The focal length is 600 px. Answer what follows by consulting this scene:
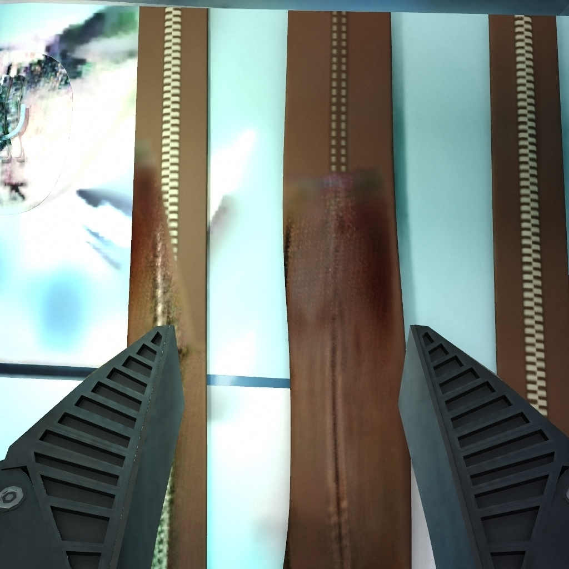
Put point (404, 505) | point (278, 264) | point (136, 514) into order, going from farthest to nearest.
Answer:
point (278, 264)
point (404, 505)
point (136, 514)

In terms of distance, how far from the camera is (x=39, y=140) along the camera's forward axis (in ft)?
0.69

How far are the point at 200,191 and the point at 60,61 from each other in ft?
0.24

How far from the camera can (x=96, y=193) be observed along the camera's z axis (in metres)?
0.20

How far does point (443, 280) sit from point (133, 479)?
0.12 metres

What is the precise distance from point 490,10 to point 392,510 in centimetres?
14.2

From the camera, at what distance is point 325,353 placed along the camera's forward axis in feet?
0.60

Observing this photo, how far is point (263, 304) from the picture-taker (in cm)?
19.3

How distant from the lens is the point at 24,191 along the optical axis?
0.671 feet

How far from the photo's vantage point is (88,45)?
21.7 centimetres

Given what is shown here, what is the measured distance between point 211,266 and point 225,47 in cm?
8.1

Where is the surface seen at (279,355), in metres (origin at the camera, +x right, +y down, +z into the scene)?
(-0.001, 0.023, 0.189)

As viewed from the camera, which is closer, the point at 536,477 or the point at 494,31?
the point at 536,477

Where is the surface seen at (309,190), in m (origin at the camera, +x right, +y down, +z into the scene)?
(0.008, -0.031, 0.197)

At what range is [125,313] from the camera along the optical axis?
194 mm

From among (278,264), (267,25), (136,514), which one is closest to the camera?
(136,514)

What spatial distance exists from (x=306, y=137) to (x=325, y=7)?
129 millimetres

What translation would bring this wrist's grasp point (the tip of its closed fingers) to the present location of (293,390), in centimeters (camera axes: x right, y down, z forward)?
(0.1, 1.4, 2.7)

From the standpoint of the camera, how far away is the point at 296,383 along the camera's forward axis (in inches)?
7.19

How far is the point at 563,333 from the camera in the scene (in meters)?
0.19

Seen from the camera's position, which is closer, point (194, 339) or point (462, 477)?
point (462, 477)

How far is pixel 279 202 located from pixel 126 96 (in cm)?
6.8

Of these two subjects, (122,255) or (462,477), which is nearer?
(462,477)

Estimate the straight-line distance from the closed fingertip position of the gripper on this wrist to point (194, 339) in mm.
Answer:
46

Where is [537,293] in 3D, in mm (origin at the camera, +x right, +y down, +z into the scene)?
(79, 3, 188)

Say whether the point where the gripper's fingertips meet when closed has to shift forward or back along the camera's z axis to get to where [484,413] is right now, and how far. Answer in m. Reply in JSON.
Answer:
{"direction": "back", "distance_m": 0.032}

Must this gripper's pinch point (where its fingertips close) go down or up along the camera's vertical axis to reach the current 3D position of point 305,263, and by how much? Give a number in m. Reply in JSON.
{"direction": "up", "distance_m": 0.025}
